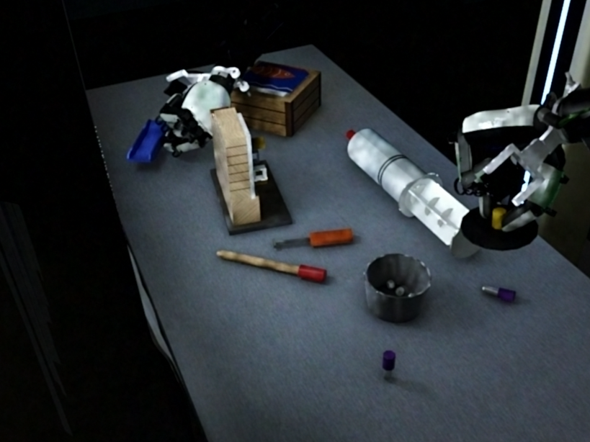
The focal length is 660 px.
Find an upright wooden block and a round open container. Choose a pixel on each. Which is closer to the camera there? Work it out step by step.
Upright wooden block: pixel (238, 175), depth ~ 103.7 cm
Round open container: pixel (402, 305), depth ~ 89.3 cm
Depths: 89.3 < 103.7
Closer: round open container
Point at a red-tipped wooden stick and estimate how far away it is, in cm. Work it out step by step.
Location: (268, 263)
Opposite edges: (216, 252), (326, 276)
Apparent size = sqrt((326 - 216)**2 + (276 - 252)**2) = 113 px
Actual size ~ 18.2 cm
Depth = focal length * actual size / apparent size = 660 * 18.2 / 113 = 106.3 cm
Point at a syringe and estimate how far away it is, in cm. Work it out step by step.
Location: (407, 176)
Opposite edges: (399, 209), (435, 173)
Apparent size = sqrt((435 - 399)**2 + (209 - 173)**2) = 51 px
Actual size ~ 8.2 cm
Depth = focal length * actual size / apparent size = 660 * 8.2 / 51 = 106.1 cm
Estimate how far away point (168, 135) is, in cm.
123.1
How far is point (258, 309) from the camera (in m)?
0.952
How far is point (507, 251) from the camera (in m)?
1.036
